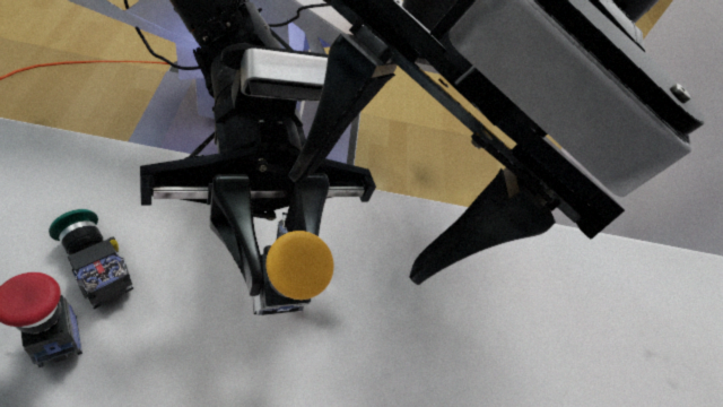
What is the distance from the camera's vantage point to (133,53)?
164.8 centimetres

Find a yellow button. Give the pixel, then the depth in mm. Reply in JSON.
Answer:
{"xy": [292, 285], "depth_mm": 258}

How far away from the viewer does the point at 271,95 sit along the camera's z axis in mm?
319

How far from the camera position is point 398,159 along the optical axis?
5.250ft

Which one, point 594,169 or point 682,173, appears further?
point 682,173

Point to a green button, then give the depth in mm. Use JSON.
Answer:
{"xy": [101, 266], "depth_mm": 385}

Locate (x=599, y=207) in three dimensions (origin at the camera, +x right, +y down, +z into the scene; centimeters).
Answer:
(10.3, 0.2, 21.1)

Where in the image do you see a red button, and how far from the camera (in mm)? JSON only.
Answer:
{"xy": [25, 304], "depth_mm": 309}

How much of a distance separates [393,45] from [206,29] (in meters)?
0.246

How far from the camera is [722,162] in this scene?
0.637 metres

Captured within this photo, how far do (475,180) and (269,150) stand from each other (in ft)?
4.466

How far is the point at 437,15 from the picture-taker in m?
0.609

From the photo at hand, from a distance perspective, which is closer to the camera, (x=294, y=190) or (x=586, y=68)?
(x=586, y=68)

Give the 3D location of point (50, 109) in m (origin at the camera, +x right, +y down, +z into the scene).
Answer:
(-0.914, -0.277, 1.429)

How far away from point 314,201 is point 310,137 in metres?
0.110

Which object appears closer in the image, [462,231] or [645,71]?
[645,71]

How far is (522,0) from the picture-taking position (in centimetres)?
12.4

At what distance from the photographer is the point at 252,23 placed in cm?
40.4

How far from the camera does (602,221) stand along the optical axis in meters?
0.215

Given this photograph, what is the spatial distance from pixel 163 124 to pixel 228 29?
36.71 inches
